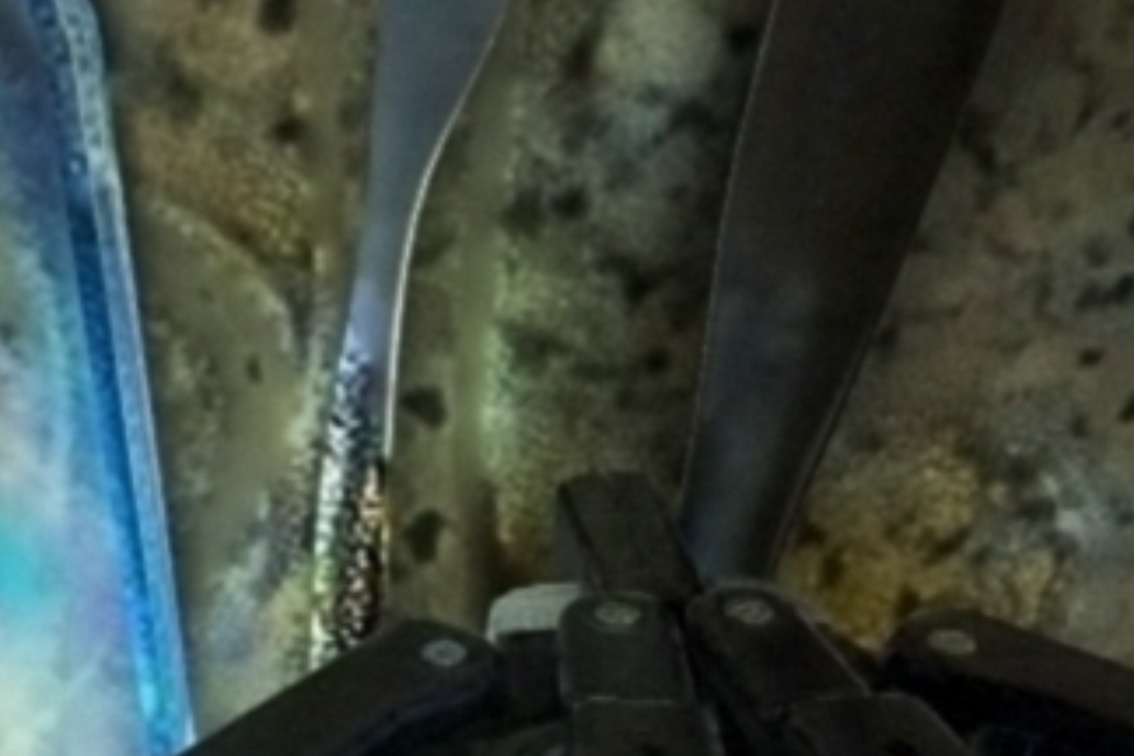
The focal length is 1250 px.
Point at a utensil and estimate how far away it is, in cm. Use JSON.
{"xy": [421, 113], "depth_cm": 16.2}
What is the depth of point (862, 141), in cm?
15.1
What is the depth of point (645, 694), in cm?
11.1
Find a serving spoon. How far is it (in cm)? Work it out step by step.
Location: (817, 148)
Edges: (725, 216), (895, 285)
Apparent size = sqrt((895 - 725)^2 + (285 - 216)^2) = 183 px
Real size: about 2.3 cm
Depth = focal length * real size / apparent size = 1250 * 2.3 / 183 = 15.7 cm
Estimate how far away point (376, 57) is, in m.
0.160
